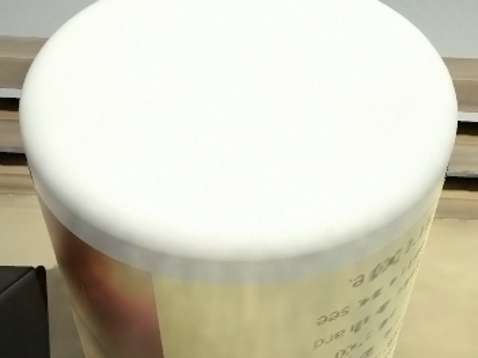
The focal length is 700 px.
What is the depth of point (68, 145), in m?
0.077
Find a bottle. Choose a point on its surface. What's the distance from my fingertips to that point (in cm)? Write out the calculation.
Where the fingertips would meet: at (309, 307), depth ~ 11.2 cm
Bottle: at (291, 201), depth ~ 7.2 cm
Ahead = object depth - fingertip depth = 7.2 - 11.2 = -4.0 cm
Right of the fingertips ~ -0.5 cm
Down from the fingertips ~ -1.8 cm
Total distance = sqrt(ahead**2 + right**2 + down**2) = sqrt((-4.0)**2 + (-0.5)**2 + (-1.8)**2) = 4.4 cm
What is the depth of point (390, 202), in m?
0.074
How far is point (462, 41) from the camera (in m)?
0.265
